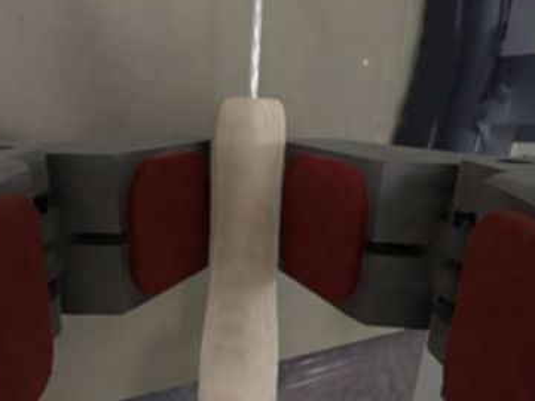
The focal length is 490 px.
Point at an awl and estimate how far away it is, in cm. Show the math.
Position in the image: (234, 360)
Endpoints: (217, 161), (282, 164)
Size in pixels = √((282 - 217)² + (164 - 161)²) = 65 px
True size ≈ 1.6 cm
Depth = focal length · true size / size in pixels = 490 · 1.6 / 65 = 12.1 cm
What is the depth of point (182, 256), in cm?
11.7
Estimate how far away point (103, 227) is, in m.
0.099
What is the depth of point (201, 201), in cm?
12.0
